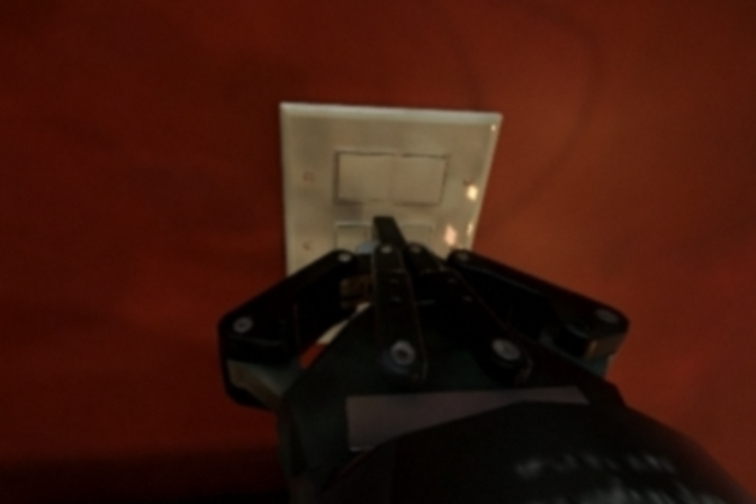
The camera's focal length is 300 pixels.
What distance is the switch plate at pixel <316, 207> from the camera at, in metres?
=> I'd estimate 0.182 metres.
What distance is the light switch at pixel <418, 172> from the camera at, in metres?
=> I'd estimate 0.174 metres.
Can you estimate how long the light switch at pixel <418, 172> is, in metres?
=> 0.059 metres or so.
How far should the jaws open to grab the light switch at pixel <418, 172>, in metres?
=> 0.027 metres
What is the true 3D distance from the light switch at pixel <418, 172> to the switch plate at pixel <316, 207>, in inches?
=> I'd say 2.5 inches.
